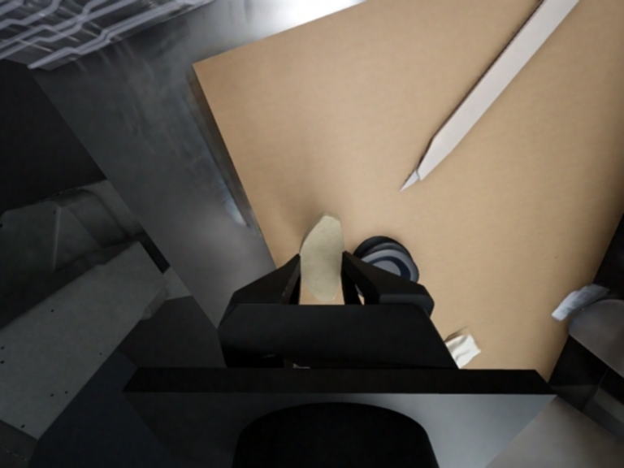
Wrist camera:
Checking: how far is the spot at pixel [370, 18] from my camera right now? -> 139 mm.
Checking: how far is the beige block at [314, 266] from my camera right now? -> 150 mm.
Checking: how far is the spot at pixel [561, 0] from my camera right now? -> 130 mm.
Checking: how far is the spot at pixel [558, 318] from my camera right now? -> 263 mm.
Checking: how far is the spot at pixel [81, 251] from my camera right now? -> 644 mm.
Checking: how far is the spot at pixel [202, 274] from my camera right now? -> 242 mm.
